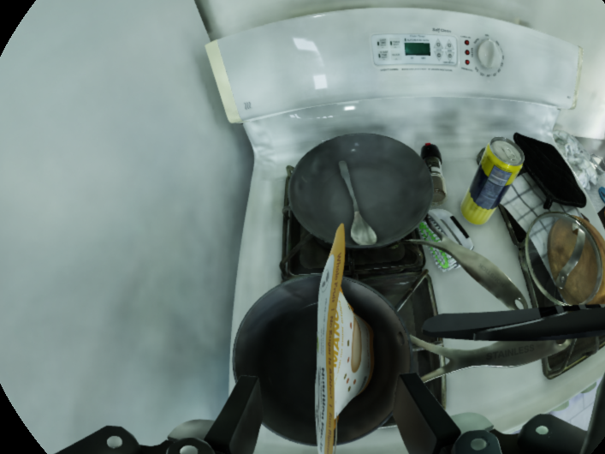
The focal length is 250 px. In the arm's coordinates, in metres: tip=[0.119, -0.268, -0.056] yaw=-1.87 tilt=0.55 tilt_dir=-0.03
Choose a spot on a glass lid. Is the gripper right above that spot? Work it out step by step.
Glass lid: at (560, 239)
Going straight down, the gripper lands at: (333, 388)
Error right in the picture ≈ 0.339 m
Error up in the picture ≈ 0.119 m
Picture right, in the arm's axes = (cos(yaw), sin(yaw)) = (cos(-1.87), sin(-1.87)) = (-0.295, -0.956)
Picture up, in the arm's axes = (-sin(yaw), cos(yaw)) = (0.956, -0.295)
Move = error right × picture right + error up × picture up = 0.339 × (-0.295, -0.956) + 0.119 × (0.956, -0.295) = (0.014, -0.359) m
Goal = tip + move = (0.119, -0.268) + (0.014, -0.359) = (0.133, -0.627) m
Distance to move = √(0.014² + (-0.359)²) = 0.359 m
Lined up (within 0.02 m)? 0.359 ≥ 0.02, so no
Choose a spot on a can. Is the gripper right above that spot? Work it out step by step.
Can: at (495, 170)
Going straight down, the gripper lands at: (333, 388)
Error right in the picture ≈ 0.206 m
Error up in the picture ≈ 0.204 m
Picture right, in the arm's axes = (cos(yaw), sin(yaw)) = (cos(-1.87), sin(-1.87)) = (-0.295, -0.956)
Picture up, in the arm's axes = (-sin(yaw), cos(yaw)) = (0.956, -0.295)
Move = error right × picture right + error up × picture up = 0.206 × (-0.295, -0.956) + 0.204 × (0.956, -0.295) = (0.134, -0.257) m
Goal = tip + move = (0.119, -0.268) + (0.134, -0.257) = (0.253, -0.525) m
Distance to move = √(0.134² + (-0.257)²) = 0.290 m
Lined up (within 0.02 m)? 0.290 ≥ 0.02, so no
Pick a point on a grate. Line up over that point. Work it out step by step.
Grate: at (435, 309)
Going straight down, the gripper lands at: (333, 388)
Error right in the picture ≈ 0.118 m
Error up in the picture ≈ 0.069 m
Picture right, in the arm's axes = (cos(yaw), sin(yaw)) = (cos(-1.87), sin(-1.87)) = (-0.295, -0.956)
Picture up, in the arm's axes = (-sin(yaw), cos(yaw)) = (0.956, -0.295)
Move = error right × picture right + error up × picture up = 0.118 × (-0.295, -0.956) + 0.069 × (0.956, -0.295) = (0.031, -0.133) m
Goal = tip + move = (0.119, -0.268) + (0.031, -0.133) = (0.150, -0.401) m
Distance to move = √(0.031² + (-0.133)²) = 0.137 m
Lined up before moving (within 0.02 m)? 0.137 ≥ 0.02, so no
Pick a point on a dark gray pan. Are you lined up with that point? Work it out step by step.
Dark gray pan: at (394, 184)
Going straight down, the gripper lands at: (333, 388)
Error right in the picture ≈ 0.083 m
Error up in the picture ≈ 0.259 m
Picture right, in the arm's axes = (cos(yaw), sin(yaw)) = (cos(-1.87), sin(-1.87)) = (-0.295, -0.956)
Picture up, in the arm's axes = (-sin(yaw), cos(yaw)) = (0.956, -0.295)
Move = error right × picture right + error up × picture up = 0.083 × (-0.295, -0.956) + 0.259 × (0.956, -0.295) = (0.223, -0.156) m
Goal = tip + move = (0.119, -0.268) + (0.223, -0.156) = (0.342, -0.424) m
Distance to move = √(0.223² + (-0.156)²) = 0.272 m
Lined up (within 0.02 m)? 0.272 ≥ 0.02, so no
